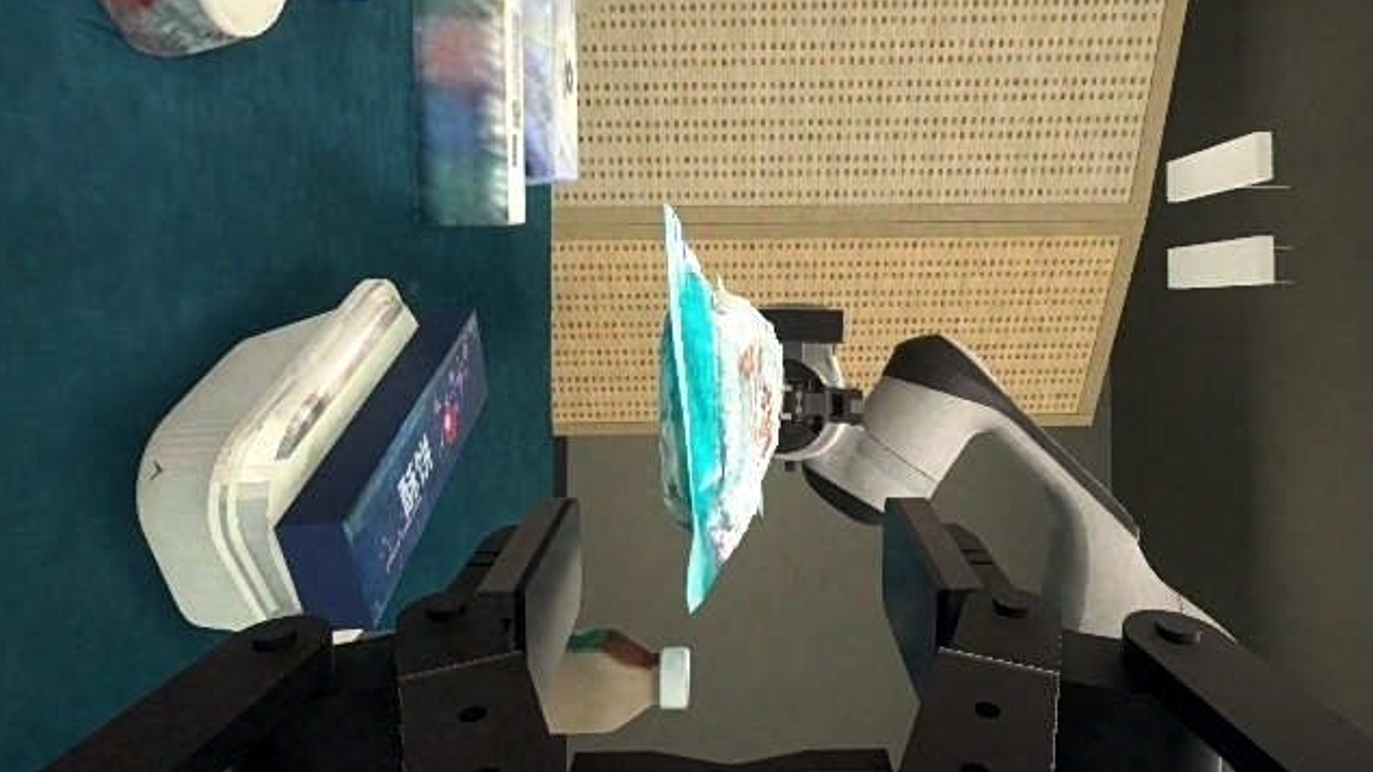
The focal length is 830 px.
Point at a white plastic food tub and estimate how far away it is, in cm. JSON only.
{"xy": [197, 589], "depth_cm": 36.1}
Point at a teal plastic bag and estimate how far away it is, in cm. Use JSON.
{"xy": [697, 383], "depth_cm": 37.3}
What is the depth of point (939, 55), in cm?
133.8
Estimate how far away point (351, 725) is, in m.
0.096
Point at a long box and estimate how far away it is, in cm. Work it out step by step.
Pixel: (483, 161)
Edges: (413, 50), (523, 49)
Span in pixels = sqrt((523 - 413)**2 + (50 - 49)**2) = 110 px
Actual span ~ 8.5 cm
Depth = focal length * actual span / span in pixels = 830 * 8.5 / 110 = 64.1 cm
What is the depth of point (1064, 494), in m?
0.705
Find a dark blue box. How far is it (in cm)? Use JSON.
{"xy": [418, 435], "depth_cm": 38.7}
